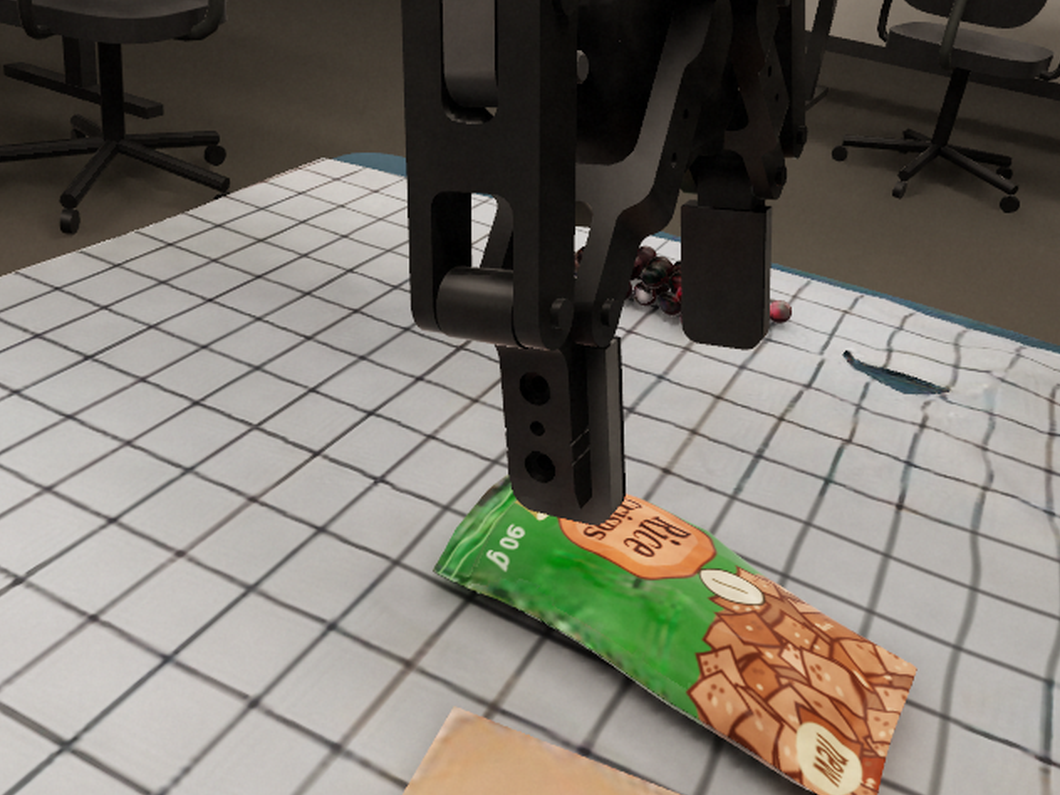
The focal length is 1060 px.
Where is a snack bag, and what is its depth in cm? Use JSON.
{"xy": [815, 680], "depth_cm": 40.6}
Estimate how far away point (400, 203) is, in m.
0.866
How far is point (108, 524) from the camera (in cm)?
47.0
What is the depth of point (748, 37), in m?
0.215
